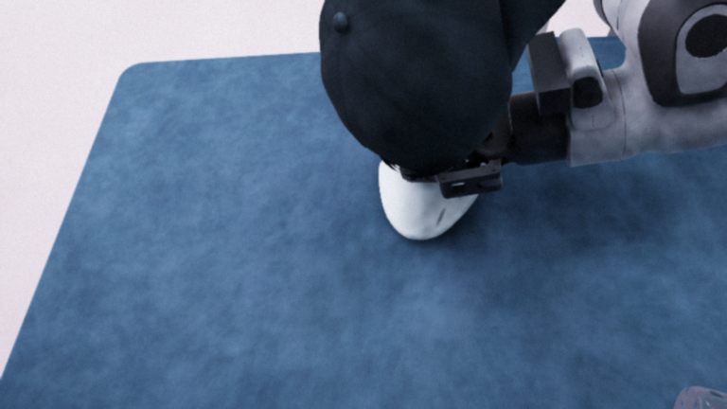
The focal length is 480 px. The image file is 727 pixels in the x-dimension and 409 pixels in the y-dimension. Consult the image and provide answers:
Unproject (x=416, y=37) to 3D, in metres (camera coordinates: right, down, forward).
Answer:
(0.038, -0.121, 0.347)

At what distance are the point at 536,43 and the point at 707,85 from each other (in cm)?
14.3

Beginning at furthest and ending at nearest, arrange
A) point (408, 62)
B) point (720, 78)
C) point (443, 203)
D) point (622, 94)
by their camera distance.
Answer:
point (443, 203), point (622, 94), point (720, 78), point (408, 62)

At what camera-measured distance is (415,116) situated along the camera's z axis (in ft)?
1.22

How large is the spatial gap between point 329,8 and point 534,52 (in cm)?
19.2

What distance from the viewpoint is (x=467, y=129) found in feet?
1.26

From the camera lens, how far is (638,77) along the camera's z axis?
418mm

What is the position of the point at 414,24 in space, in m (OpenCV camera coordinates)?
(0.037, -0.131, 0.347)

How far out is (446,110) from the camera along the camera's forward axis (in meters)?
0.37

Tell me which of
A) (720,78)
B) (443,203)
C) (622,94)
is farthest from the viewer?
(443,203)

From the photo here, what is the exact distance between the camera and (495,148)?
47.1 cm

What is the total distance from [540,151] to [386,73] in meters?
0.19

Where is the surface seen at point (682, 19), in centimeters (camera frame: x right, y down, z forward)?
(23.7, -13.8, 35.7)

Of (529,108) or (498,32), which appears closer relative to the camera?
(498,32)

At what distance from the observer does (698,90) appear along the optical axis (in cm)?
38.7

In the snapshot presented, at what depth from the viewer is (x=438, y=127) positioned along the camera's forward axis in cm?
37.8

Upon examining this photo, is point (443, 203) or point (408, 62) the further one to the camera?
point (443, 203)

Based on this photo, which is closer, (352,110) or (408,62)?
(408,62)

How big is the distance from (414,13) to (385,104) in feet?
0.23

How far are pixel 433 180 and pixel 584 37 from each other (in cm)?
18.6

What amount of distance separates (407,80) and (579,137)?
0.619ft

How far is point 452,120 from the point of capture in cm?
37.5

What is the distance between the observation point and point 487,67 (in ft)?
1.22
